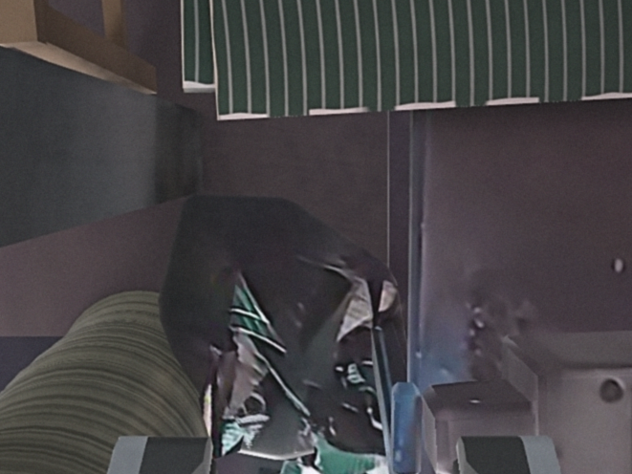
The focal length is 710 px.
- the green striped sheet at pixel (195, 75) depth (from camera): 40 centimeters
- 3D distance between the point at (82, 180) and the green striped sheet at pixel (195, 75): 30 centimeters
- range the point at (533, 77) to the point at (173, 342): 69 centimeters
